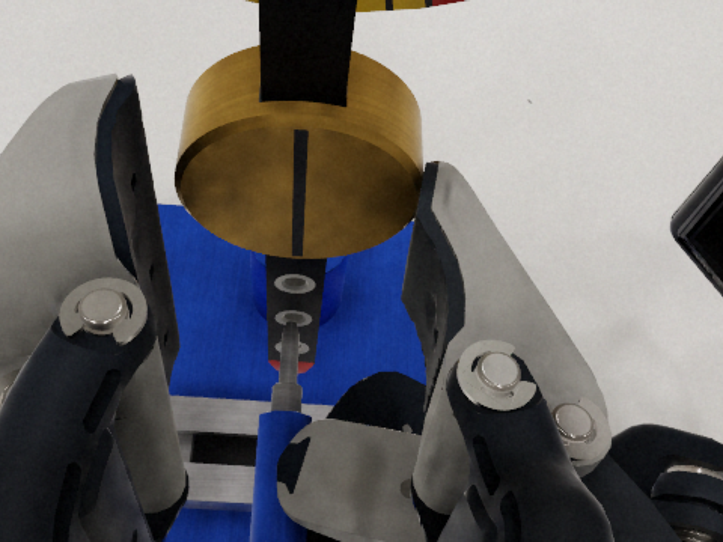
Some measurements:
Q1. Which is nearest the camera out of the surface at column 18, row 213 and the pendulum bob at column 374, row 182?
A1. The surface at column 18, row 213

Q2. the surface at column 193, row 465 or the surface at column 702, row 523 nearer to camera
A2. The surface at column 702, row 523

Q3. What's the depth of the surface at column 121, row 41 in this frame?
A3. About 0.379 metres

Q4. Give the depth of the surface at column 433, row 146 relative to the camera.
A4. About 0.362 metres

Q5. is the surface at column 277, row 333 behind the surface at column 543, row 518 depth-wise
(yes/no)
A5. Yes

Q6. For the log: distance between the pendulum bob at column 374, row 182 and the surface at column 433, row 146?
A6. About 0.252 metres

